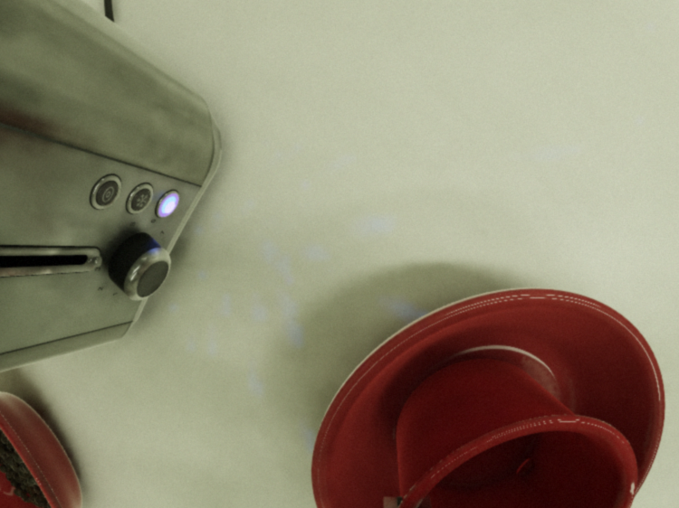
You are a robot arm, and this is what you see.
the red bowl located at <33, 442> further than 9.4 cm from cam
True or false?
Answer: True.
If you measured straight from the red bowl located at <33, 442> to the spot at <52, 448> with a ruler, what would you get? Measure in cm.
Answer: 1.9 cm.
Estimate the distance that separates the spot at <138, 130> and the spot at <383, 299>. Measure in cm.
Answer: 13.3 cm.
Can you tell how far the spot at <502, 497> is from the camera? Measure in cm.
Answer: 15.2 cm.
For this image, determine the depth of the spot at <138, 130>. Measure in cm.
Answer: 11.2 cm.
is the camera less than 8.2 cm away from the spot at <312, 172>
True or false?
Answer: False.
What's the camera depth reading for the spot at <449, 25>? Measure in cm.
Answer: 17.2 cm.
